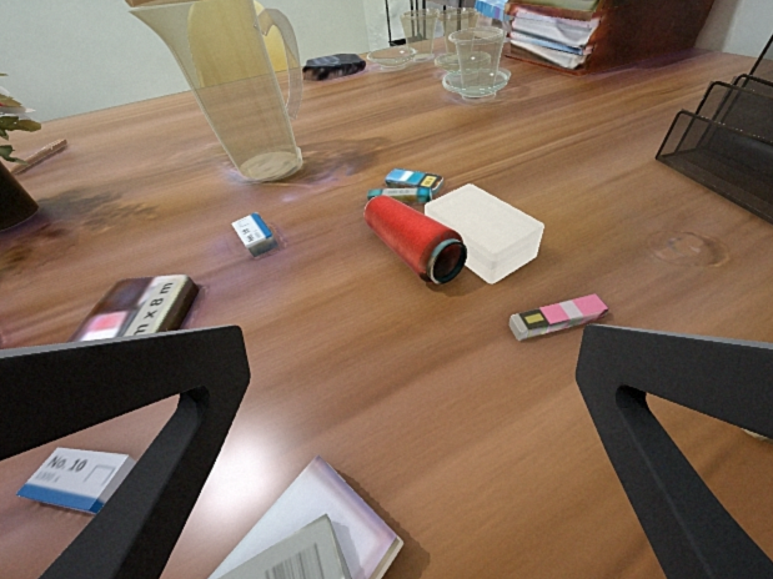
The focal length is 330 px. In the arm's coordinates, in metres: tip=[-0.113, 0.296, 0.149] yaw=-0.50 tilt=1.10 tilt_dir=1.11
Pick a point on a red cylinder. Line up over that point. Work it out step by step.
Red cylinder: at (441, 263)
Where the gripper would land: (434, 498)
Offset right in the picture: about 0.014 m
Offset up in the picture: about 0.171 m
Picture right, in the arm's axes = (cos(yaw), sin(yaw)) = (cos(-0.50), sin(-0.50)) = (0.878, -0.479)
Picture up, in the arm's axes = (-sin(yaw), cos(yaw)) = (0.479, 0.878)
Move = offset right * picture right + offset up * picture up = 0.014 * (0.878, -0.479) + 0.171 * (0.479, 0.878) = (0.094, 0.143) m
Target = tip + move = (-0.113, 0.296) + (0.094, 0.143) = (-0.019, 0.439) m
Distance to move = sqrt(0.094^2 + 0.143^2) = 0.171 m
Lined up already (within 0.02 m)? 0.171 >= 0.02, so no
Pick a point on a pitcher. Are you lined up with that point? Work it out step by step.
Pitcher: at (212, 39)
Where the gripper would land: (434, 498)
Offset right in the picture: about -0.202 m
Offset up in the picture: about 0.370 m
Picture right, in the arm's axes = (cos(yaw), sin(yaw)) = (cos(-0.50), sin(-0.50)) = (0.878, -0.479)
Picture up, in the arm's axes = (-sin(yaw), cos(yaw)) = (0.479, 0.878)
Move = offset right * picture right + offset up * picture up = -0.202 * (0.878, -0.479) + 0.370 * (0.479, 0.878) = (0.000, 0.422) m
Target = tip + move = (-0.113, 0.296) + (0.000, 0.422) = (-0.113, 0.718) m
Distance to move = sqrt(0.000^2 + 0.422^2) = 0.422 m
Lined up (within 0.02 m)? 0.422 >= 0.02, so no
